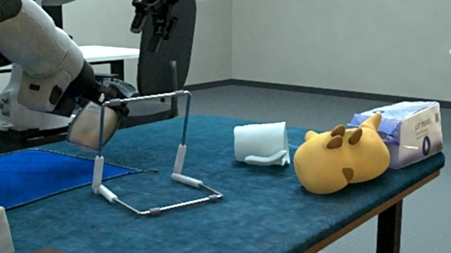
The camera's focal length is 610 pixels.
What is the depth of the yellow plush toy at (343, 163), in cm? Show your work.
True size ≈ 9.1 cm
Edge pixels: (334, 128), (349, 182)
Size in pixels = sqrt((349 - 334)^2 + (182 - 128)^2) = 56 px
Distance = focal length * true size / size in pixels = 610 * 9.1 / 56 = 99.1 cm
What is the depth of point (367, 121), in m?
1.09
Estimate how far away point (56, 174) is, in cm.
107.2
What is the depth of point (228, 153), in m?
1.25
